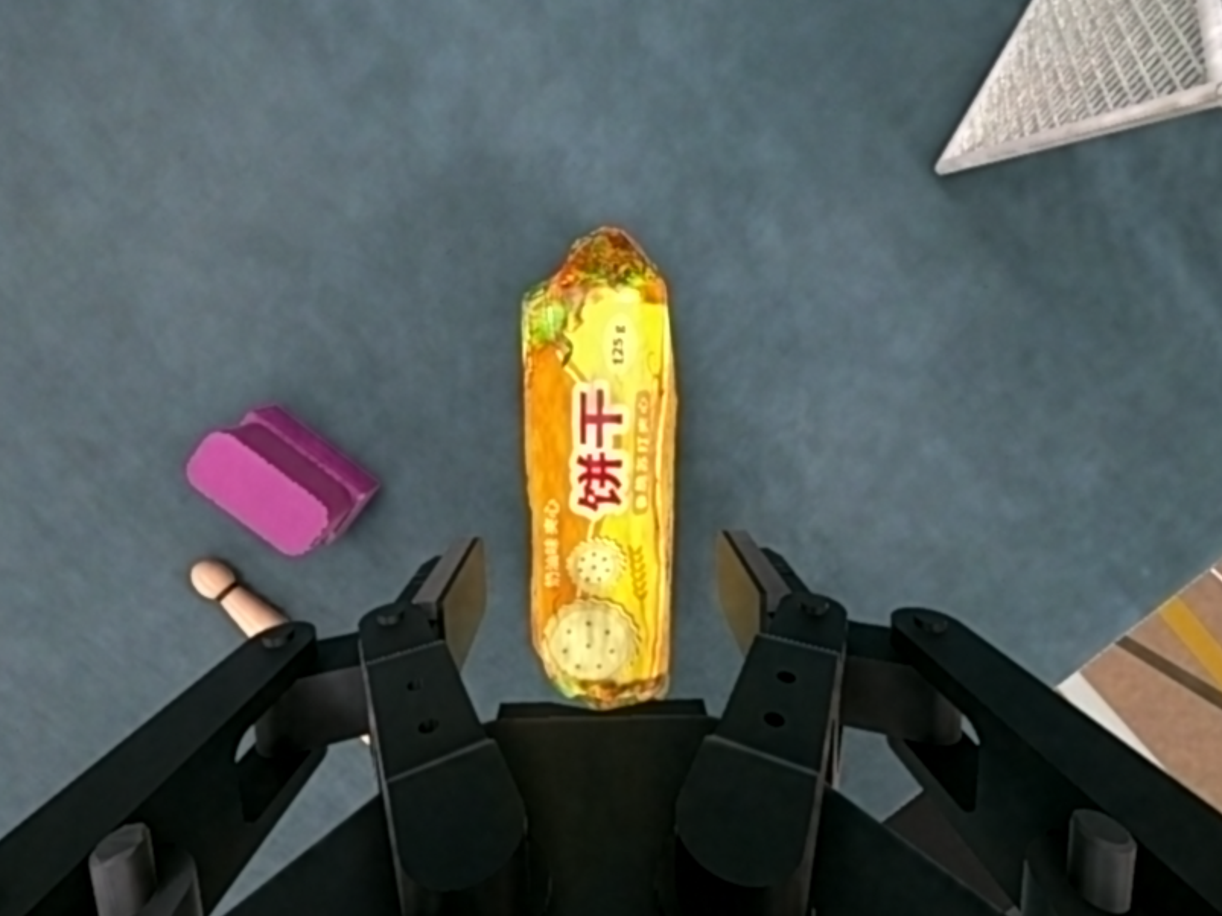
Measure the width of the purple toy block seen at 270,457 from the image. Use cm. 4.8
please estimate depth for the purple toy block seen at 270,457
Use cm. 21.9
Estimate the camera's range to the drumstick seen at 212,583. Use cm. 25.0
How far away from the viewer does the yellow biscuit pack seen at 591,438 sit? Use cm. 19.4
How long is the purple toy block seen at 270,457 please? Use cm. 6.9
